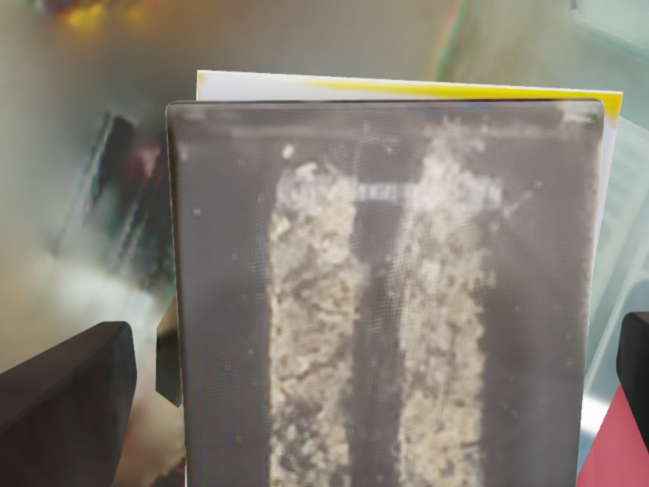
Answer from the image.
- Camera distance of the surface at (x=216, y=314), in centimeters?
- Roughly 10.9 cm.
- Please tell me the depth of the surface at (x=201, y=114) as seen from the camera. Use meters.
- Roughly 0.103 m.
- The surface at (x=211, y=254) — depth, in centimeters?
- Roughly 10.7 cm.
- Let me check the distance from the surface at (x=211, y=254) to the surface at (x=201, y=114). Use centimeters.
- Roughly 2.0 cm.
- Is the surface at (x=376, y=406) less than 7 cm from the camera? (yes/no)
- No.
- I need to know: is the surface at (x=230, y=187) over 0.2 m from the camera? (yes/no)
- No.
